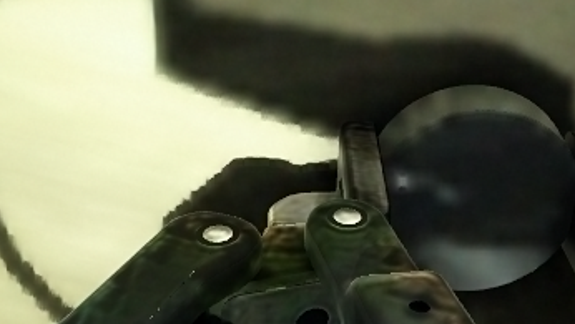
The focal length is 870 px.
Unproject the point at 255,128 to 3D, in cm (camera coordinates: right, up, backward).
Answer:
(-0.6, 0.7, -17.2)

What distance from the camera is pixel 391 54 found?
165 mm

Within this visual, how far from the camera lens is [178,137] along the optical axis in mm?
173

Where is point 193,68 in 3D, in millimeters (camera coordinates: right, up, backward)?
(-18, 18, -167)

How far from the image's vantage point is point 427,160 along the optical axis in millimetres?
158

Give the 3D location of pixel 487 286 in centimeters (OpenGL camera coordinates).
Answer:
(4.0, -2.5, -17.1)

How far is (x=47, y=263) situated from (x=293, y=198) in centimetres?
6.8

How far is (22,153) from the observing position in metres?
0.175

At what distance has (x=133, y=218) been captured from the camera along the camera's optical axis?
0.593 feet

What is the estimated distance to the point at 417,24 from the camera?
6.39 inches

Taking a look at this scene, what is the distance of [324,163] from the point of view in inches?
6.89

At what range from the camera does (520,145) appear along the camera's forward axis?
0.512 feet

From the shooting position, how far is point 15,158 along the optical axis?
175 mm

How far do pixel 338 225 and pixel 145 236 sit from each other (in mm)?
69
